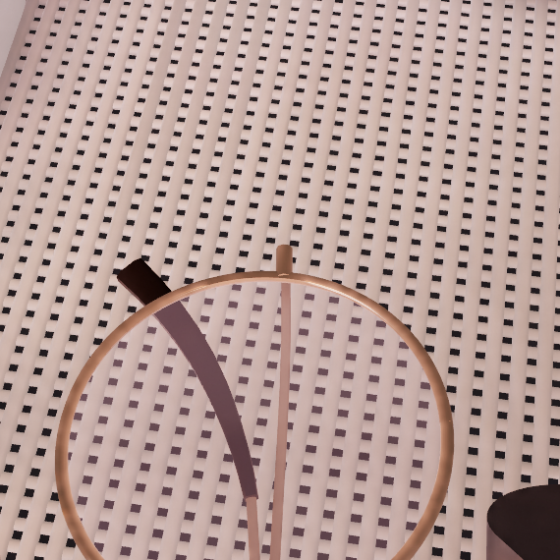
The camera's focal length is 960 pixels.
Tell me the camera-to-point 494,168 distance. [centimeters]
roughly 21.7 centimetres
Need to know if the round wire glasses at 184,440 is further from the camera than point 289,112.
no
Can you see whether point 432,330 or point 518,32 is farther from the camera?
point 518,32
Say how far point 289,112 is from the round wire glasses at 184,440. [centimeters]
roughly 12.0 centimetres
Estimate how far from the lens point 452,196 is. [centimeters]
roughly 21.3 centimetres
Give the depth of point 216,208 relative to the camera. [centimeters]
roughly 21.1 centimetres
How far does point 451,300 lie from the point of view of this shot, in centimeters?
roughly 20.1 centimetres
